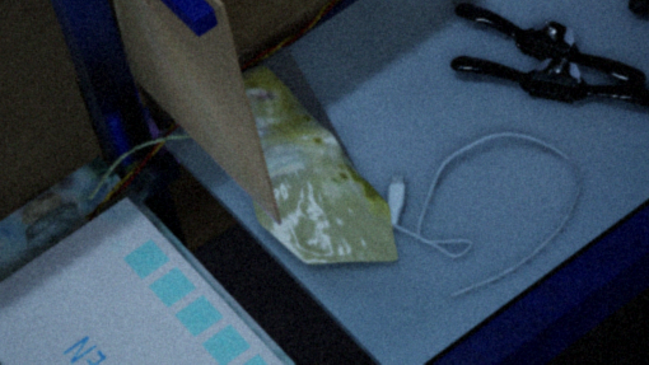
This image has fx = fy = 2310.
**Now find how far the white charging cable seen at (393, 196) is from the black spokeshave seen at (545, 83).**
~0.19 m

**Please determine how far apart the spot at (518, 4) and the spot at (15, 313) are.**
~0.58 m

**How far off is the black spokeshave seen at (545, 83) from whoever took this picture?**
~2.20 m

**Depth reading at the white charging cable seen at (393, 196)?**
~2.15 m

